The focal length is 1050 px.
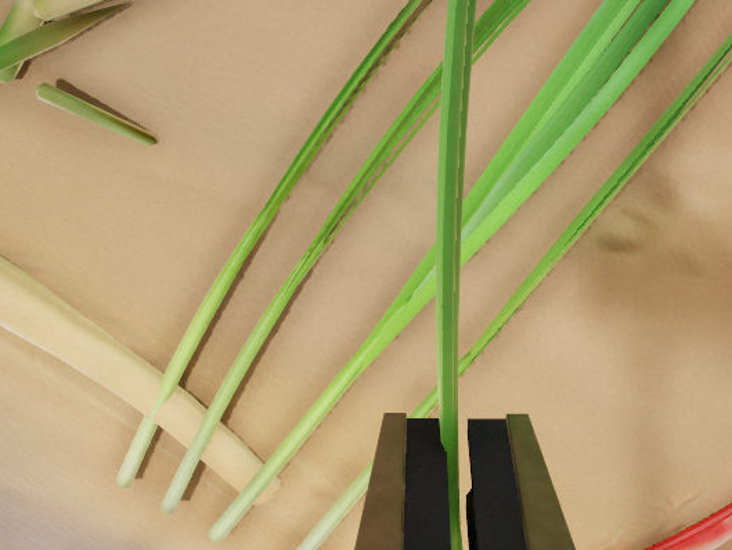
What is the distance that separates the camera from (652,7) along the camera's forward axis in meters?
0.275

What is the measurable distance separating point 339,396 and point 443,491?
0.147 metres

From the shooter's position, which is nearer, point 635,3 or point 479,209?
point 635,3

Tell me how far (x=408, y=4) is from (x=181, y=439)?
0.491 feet

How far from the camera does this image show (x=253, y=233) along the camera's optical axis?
0.994ft

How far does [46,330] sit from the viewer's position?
0.319 metres

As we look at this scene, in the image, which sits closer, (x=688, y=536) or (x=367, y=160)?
(x=367, y=160)

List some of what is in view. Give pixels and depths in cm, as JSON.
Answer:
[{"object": "thin red strand", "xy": [688, 534], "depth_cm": 32.8}, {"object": "long green plant", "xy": [569, 119], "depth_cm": 28.8}, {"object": "long green leaf", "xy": [446, 194], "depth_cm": 17.2}]

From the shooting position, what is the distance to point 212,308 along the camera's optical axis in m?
0.314

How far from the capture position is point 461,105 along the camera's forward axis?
0.171m

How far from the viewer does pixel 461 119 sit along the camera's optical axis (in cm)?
17.8

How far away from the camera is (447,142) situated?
16.8 cm

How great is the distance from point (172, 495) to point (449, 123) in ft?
0.675

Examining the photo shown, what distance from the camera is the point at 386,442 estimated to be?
19.2cm

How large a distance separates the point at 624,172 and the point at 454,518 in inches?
5.01

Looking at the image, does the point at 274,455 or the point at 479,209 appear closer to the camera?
the point at 479,209

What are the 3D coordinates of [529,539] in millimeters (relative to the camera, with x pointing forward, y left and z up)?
(161, -25, -41)

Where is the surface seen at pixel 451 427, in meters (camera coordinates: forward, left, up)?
(0.190, -0.016, -0.028)
